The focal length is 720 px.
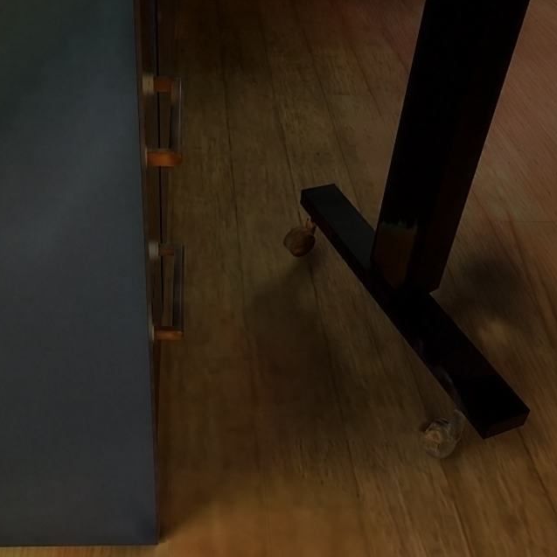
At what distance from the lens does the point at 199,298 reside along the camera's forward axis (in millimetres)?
1326

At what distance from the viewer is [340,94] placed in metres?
2.063

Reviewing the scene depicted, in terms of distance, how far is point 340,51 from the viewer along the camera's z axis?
7.587 feet

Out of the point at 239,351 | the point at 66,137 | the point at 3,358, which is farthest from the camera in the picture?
the point at 239,351

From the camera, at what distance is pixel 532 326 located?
1.347 m

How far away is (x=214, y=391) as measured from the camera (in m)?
1.148

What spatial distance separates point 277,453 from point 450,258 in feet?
2.064

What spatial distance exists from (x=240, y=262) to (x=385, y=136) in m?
0.663

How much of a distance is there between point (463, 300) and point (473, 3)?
2.068 ft

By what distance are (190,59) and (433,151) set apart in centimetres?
134.7

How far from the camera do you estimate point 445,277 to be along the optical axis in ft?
4.727

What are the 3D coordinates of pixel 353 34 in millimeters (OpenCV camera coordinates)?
(239, -787, 2431)

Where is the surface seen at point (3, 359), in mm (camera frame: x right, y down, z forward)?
(-272, 80, 687)

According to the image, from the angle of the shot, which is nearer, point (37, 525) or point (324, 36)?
point (37, 525)

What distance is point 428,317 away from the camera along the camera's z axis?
3.766ft

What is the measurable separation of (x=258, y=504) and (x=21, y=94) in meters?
0.666

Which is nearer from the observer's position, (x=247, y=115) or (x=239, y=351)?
(x=239, y=351)

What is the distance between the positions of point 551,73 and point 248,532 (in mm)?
1843

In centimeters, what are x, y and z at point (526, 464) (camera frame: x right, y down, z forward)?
(37.0, 28.0, 109.2)

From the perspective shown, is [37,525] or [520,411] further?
[520,411]

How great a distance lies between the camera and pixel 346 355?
124.2 cm

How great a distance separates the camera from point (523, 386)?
1.222m

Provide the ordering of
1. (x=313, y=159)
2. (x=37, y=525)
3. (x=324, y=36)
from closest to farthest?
1. (x=37, y=525)
2. (x=313, y=159)
3. (x=324, y=36)
